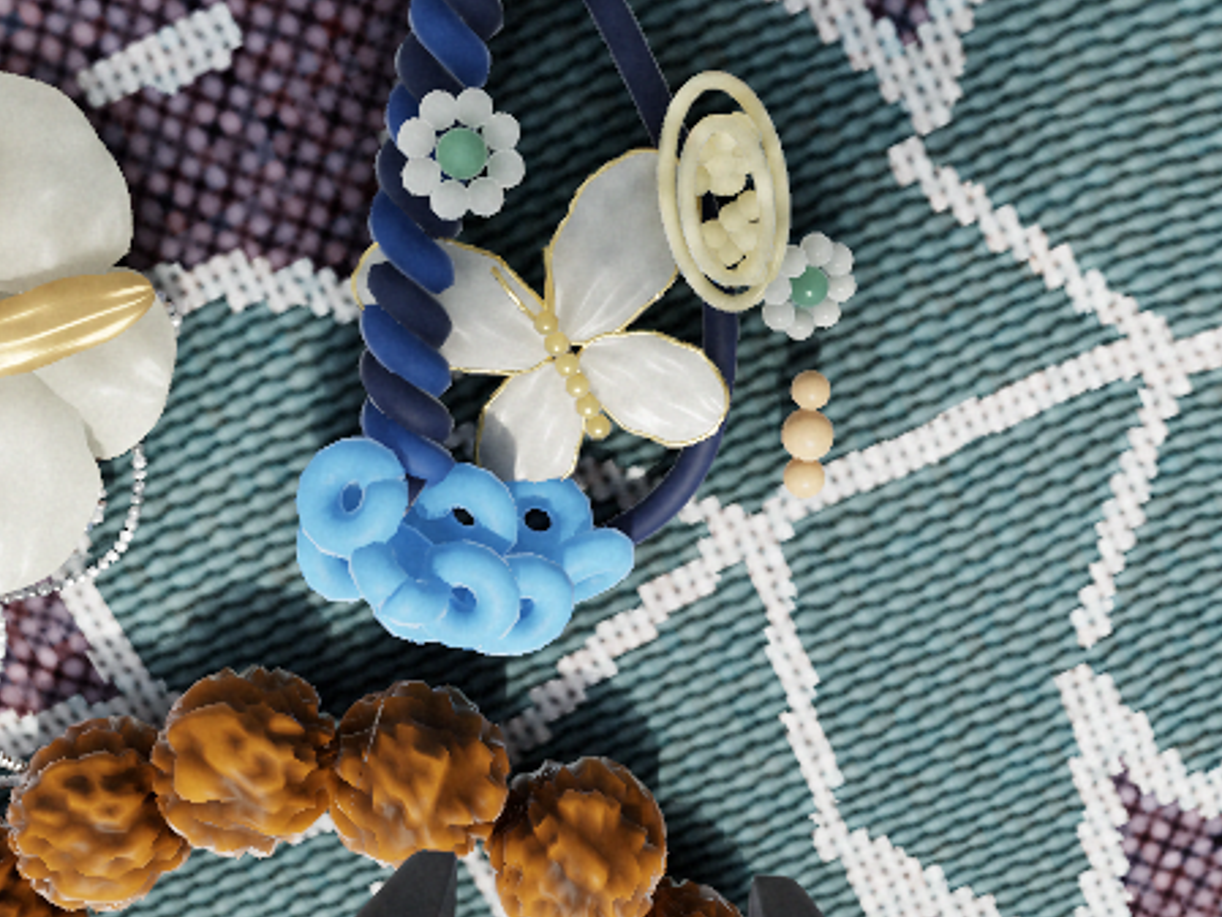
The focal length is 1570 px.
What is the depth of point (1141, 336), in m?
0.180
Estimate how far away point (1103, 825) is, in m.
0.194
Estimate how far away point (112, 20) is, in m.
0.170
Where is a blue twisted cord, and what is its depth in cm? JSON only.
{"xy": [444, 591], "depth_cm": 16.1}
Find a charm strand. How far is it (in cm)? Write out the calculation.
Pixel: (730, 151)
Edge pixels: (672, 255), (788, 185)
Size in pixels = sqrt((788 - 672)^2 + (255 - 185)^2) = 135 px
Actual size ≈ 1.4 cm
Distance from the camera = focal length * actual size / size in pixels = 1570 * 1.4 / 135 = 16.3 cm
